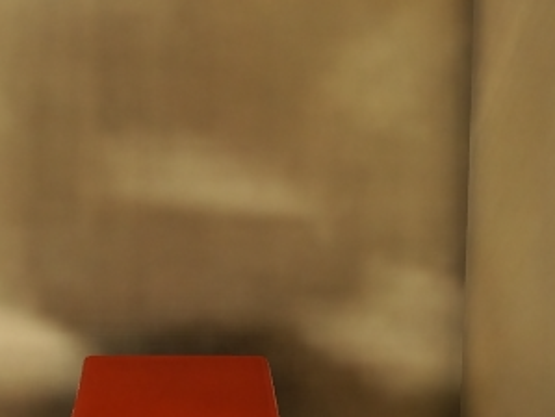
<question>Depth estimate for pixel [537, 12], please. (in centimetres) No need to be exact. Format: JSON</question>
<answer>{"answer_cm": 15}</answer>
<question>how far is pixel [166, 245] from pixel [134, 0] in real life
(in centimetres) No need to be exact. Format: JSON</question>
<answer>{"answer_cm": 4}</answer>
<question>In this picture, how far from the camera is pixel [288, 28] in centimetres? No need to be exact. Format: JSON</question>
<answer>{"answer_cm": 17}</answer>
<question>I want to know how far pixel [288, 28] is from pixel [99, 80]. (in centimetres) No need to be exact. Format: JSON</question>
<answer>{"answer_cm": 3}</answer>
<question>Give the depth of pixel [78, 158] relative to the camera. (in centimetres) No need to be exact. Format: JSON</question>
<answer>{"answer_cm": 18}</answer>
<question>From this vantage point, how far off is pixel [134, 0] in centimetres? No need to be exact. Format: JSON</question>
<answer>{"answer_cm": 17}</answer>
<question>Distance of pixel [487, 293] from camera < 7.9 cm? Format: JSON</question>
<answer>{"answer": false}</answer>
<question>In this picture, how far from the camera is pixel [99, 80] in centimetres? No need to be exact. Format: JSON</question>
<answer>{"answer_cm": 17}</answer>
